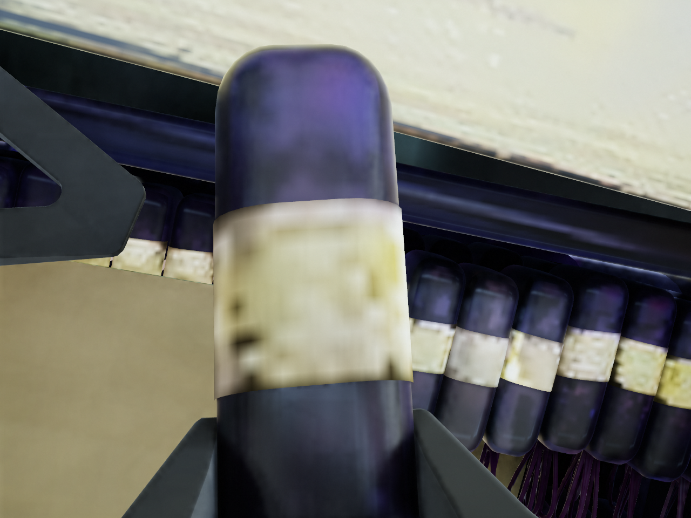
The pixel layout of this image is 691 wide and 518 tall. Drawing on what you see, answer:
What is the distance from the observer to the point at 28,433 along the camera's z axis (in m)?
0.422

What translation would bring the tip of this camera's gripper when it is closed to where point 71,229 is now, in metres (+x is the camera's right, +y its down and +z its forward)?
(-0.047, -0.032, 0.039)

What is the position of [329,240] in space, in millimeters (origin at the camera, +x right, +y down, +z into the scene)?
(-2, -2, 103)

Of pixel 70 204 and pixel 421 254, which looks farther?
pixel 421 254

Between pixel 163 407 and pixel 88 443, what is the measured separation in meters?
0.042

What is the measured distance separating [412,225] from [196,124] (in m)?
0.358

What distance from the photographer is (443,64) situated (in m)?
0.228

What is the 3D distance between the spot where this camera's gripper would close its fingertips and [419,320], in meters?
0.257

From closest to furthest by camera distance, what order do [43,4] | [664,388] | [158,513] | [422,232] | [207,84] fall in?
[158,513]
[43,4]
[664,388]
[422,232]
[207,84]

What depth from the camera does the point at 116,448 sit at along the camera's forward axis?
1.397 ft

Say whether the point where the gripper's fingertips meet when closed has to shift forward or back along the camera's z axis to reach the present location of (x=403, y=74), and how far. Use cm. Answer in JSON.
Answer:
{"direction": "forward", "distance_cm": 11.3}

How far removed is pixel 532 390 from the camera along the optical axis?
376 millimetres

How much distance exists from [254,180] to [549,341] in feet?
0.956

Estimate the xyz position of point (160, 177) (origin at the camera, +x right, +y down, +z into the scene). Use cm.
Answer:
(-13.6, -6.0, 60.5)

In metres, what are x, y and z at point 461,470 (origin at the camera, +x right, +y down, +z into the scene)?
(0.013, 0.023, 0.091)

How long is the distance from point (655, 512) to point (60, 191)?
367 millimetres

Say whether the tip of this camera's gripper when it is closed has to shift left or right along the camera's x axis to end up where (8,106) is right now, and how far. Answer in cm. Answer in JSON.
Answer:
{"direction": "left", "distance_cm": 6.1}

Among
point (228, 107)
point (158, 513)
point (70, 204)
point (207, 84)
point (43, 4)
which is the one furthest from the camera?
point (207, 84)

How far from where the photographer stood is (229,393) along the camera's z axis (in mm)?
100

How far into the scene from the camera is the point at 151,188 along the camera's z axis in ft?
1.390

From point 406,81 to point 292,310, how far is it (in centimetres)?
14.1

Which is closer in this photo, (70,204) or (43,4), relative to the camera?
(70,204)

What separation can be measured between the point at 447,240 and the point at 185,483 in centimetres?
35.9

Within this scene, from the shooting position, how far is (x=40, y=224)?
0.154m

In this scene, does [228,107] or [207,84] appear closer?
[228,107]

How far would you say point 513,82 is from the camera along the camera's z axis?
230 mm

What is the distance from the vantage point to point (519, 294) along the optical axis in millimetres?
381
